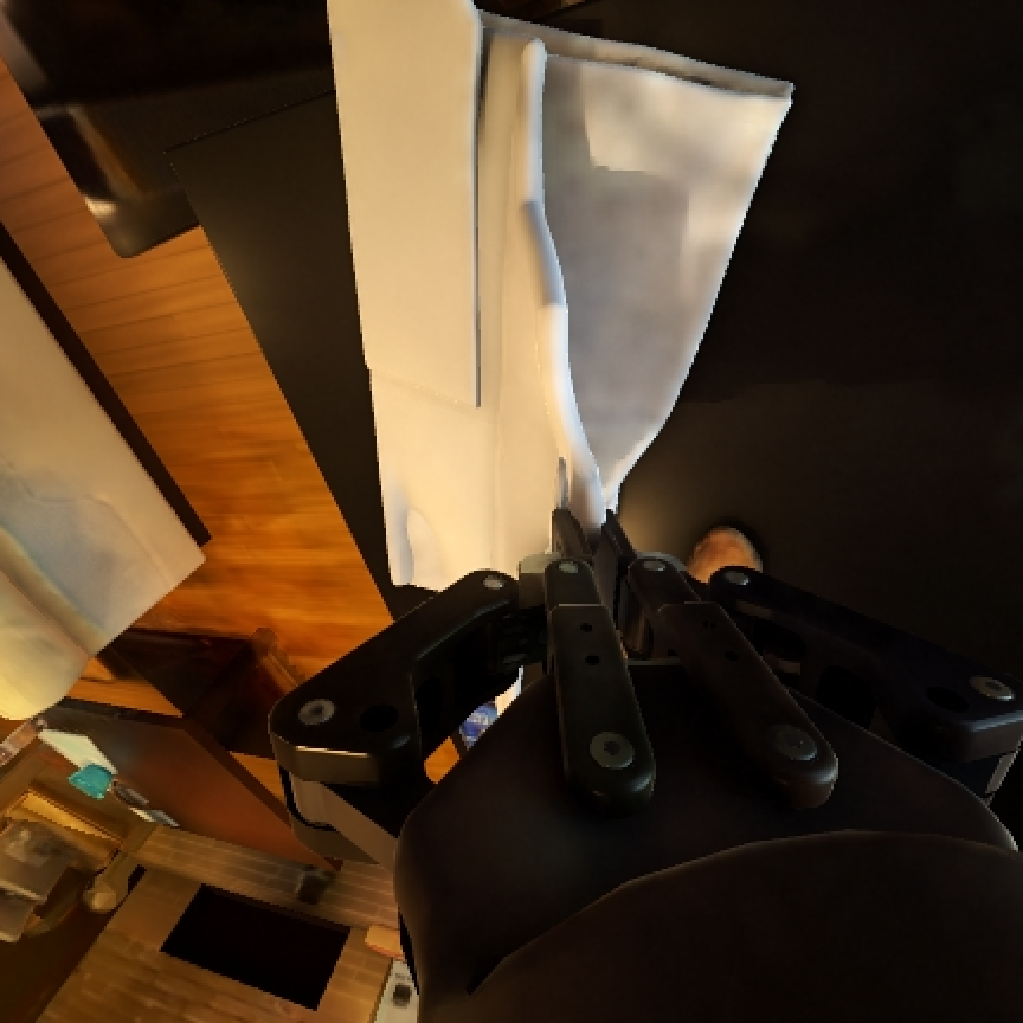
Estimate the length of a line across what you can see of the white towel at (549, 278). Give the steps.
True span ≈ 15.2 cm
Opposite edges: (357, 298), (728, 260)
Span in pixels = √((728 - 357)² + (298 - 260)²) = 373 px
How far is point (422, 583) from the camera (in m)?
0.347
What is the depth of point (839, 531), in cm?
26.1
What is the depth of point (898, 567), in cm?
26.3
